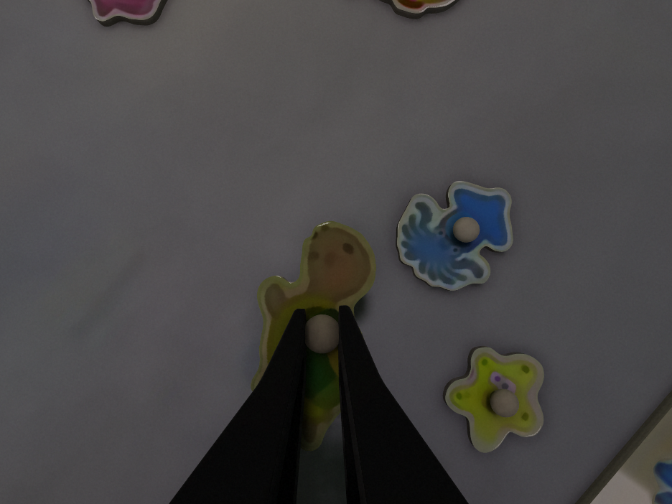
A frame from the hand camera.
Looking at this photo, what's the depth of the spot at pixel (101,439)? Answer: about 0.166 m
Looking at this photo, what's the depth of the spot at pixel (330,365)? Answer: about 0.117 m
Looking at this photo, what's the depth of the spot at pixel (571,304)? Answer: about 0.176 m
